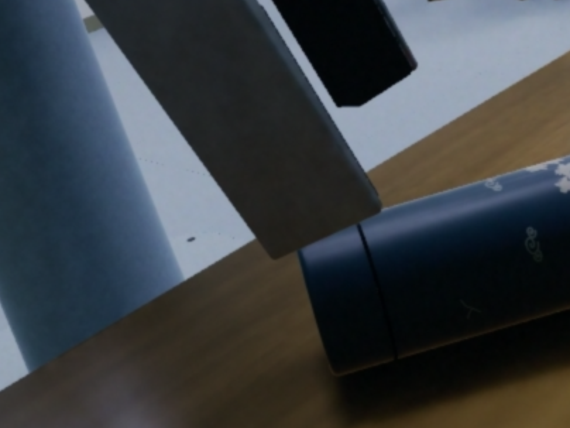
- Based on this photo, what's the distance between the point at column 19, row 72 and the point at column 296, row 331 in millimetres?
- 432 mm
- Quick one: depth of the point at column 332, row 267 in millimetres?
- 379 mm
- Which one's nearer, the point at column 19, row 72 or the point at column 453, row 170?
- The point at column 453, row 170
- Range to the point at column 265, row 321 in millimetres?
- 474 mm
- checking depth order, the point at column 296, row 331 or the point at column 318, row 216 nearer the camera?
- The point at column 318, row 216
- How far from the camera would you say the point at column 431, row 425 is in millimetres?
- 364 mm
